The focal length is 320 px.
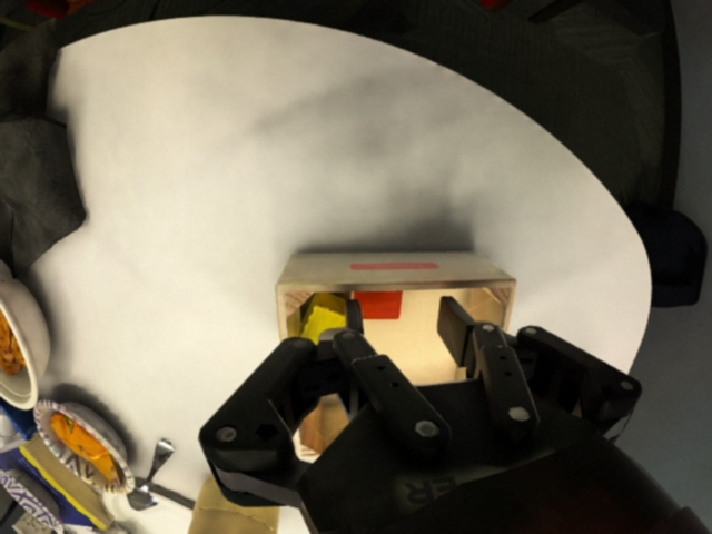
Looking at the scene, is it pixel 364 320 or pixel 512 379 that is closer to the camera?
pixel 512 379

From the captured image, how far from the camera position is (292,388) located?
4.44 inches

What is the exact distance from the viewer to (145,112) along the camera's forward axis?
0.178m

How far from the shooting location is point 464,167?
0.674 ft

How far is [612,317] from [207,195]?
37.9cm

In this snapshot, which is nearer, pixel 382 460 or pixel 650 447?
pixel 382 460

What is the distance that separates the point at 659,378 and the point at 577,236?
1421mm

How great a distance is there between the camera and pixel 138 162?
0.189m

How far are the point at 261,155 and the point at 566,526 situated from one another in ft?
0.716

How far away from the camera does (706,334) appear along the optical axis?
0.695m

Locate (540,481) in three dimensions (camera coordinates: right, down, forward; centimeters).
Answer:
(2.5, 2.9, 3.2)

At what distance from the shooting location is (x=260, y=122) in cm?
18.9

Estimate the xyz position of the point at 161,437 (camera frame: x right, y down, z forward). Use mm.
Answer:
(-203, 179, 263)

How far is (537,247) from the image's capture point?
226mm

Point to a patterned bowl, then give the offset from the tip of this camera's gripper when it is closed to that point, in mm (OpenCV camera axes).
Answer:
[77,462], offset (-378, 225, 79)

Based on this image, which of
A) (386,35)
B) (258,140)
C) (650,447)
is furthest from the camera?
(650,447)

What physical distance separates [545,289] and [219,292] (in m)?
0.258

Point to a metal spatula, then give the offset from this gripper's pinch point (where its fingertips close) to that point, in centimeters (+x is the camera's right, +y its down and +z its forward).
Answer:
(136, 501), offset (-32.3, 29.6, 11.8)

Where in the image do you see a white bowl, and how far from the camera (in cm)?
(37,343), 19.1 cm

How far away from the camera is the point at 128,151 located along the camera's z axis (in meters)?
0.185
